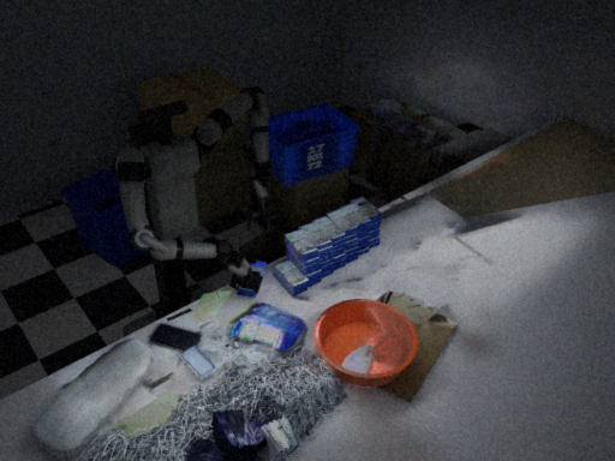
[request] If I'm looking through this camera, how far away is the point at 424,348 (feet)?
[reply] 6.4 feet
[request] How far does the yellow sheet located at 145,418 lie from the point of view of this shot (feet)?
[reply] 5.5 feet
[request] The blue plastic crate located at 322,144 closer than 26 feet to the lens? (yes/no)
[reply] yes
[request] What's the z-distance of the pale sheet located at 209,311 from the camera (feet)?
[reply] 6.7 feet
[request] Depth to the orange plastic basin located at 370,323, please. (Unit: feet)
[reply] 6.6 feet
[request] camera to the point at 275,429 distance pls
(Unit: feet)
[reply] 5.0 feet
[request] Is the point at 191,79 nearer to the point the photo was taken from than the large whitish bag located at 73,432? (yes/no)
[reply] no
